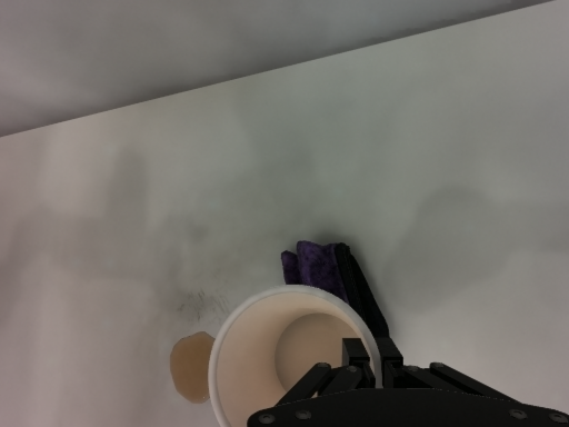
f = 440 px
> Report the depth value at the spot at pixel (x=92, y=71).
54.2 cm
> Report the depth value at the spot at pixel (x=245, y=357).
21.2 cm
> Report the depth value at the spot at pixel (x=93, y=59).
51.3 cm
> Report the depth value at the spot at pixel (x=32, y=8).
42.3 cm
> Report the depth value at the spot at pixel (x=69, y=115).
68.6 cm
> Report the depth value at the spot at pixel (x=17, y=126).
74.7 cm
